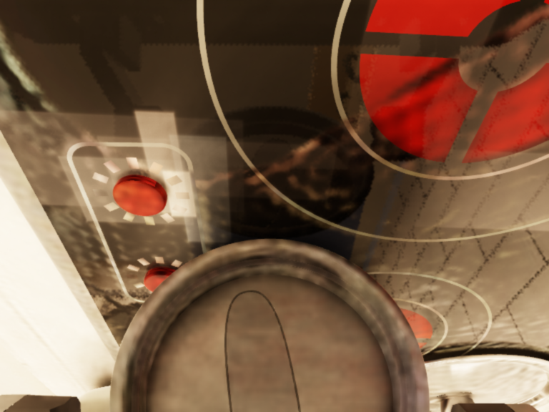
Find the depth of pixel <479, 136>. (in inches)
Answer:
~3.2 inches
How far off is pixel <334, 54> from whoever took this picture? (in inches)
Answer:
~2.7 inches
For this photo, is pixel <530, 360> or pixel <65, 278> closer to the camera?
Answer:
Pixel <65, 278>
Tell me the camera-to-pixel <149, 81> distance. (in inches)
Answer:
~2.9 inches
